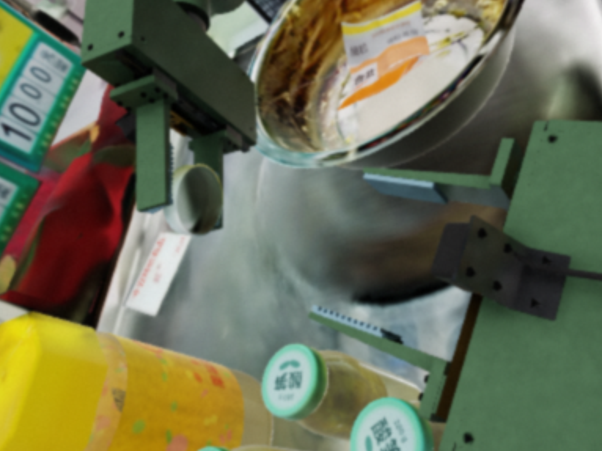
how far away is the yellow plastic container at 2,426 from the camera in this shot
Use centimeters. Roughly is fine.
38 cm.
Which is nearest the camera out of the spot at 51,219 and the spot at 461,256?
The spot at 461,256.
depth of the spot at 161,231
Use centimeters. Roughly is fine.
88 cm.
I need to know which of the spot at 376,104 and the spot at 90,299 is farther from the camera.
The spot at 90,299.
